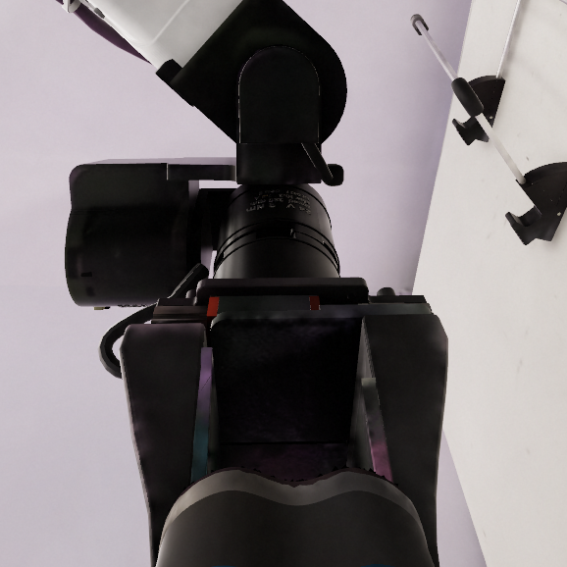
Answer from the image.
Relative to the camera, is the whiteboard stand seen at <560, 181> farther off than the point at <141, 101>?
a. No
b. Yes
a
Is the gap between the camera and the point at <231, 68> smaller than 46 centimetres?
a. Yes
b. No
a
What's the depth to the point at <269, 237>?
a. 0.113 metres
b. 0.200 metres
b
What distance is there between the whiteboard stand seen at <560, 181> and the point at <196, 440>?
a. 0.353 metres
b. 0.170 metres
a
